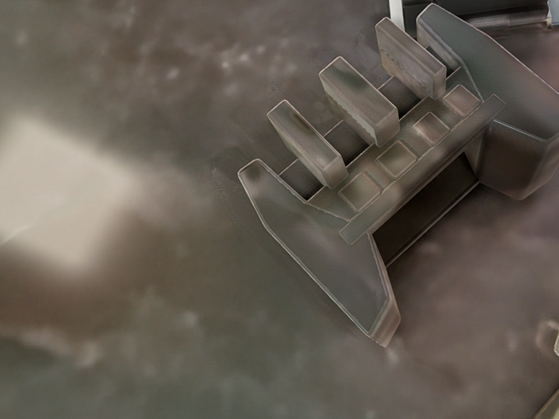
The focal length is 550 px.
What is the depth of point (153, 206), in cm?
22.6
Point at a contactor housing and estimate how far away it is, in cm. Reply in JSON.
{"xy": [345, 205], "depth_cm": 15.1}
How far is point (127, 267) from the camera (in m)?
0.220
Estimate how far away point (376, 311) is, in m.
0.141
